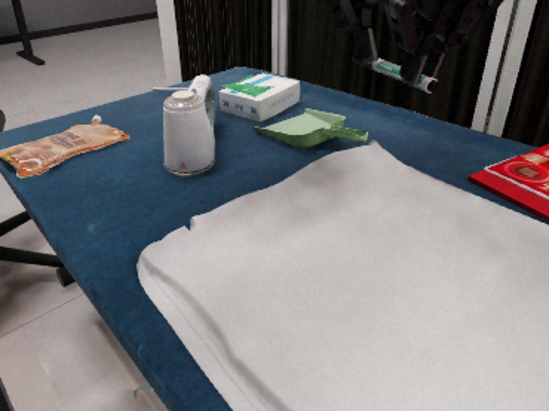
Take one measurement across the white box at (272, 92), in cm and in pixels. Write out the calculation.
Physical size: about 15.8 cm
Opposite edges: (224, 112), (300, 81)
Size in pixels = sqrt((300 - 224)^2 + (112 - 81)^2) = 82 px
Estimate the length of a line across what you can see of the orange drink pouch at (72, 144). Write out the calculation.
Physical size: about 17.3 cm
Opposite edges: (12, 164), (118, 129)
Size in pixels = sqrt((118 - 12)^2 + (164 - 129)^2) = 112 px
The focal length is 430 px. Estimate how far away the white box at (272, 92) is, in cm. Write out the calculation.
Distance from the camera = focal length * physical size / size in pixels = 430 * 15.8 / 82 = 82.9 cm
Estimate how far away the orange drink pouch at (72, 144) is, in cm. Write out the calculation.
Distance from the camera = focal length * physical size / size in pixels = 430 * 17.3 / 112 = 66.4 cm
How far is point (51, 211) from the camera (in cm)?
53.9
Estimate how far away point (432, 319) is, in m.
0.358
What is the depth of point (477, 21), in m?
0.428
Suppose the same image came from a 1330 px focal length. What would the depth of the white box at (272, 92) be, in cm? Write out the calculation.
Distance from the camera = focal length * physical size / size in pixels = 1330 * 15.8 / 82 = 256.3 cm
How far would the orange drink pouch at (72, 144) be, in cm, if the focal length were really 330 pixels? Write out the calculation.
Distance from the camera = focal length * physical size / size in pixels = 330 * 17.3 / 112 = 51.0 cm
